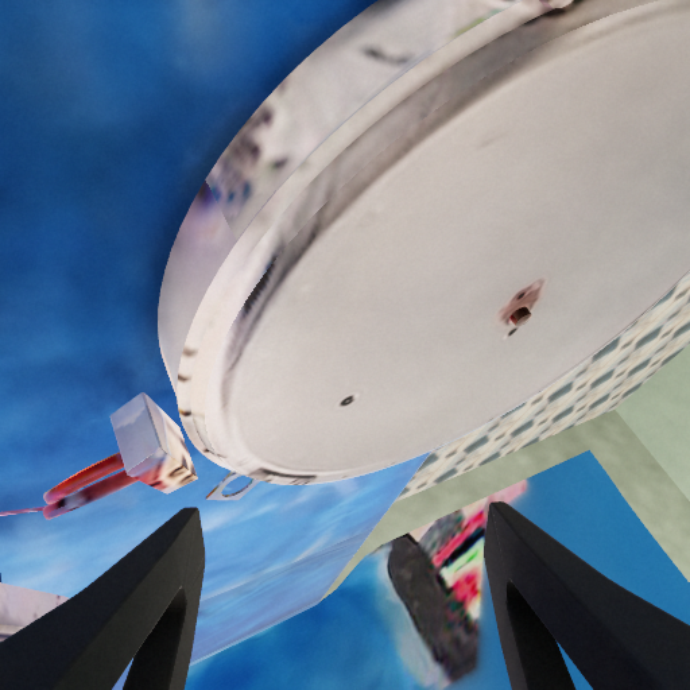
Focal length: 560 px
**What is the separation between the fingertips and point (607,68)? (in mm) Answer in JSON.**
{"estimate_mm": 98}

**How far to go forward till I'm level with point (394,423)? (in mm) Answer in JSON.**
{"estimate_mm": 76}

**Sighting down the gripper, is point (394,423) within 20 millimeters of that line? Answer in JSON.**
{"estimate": false}

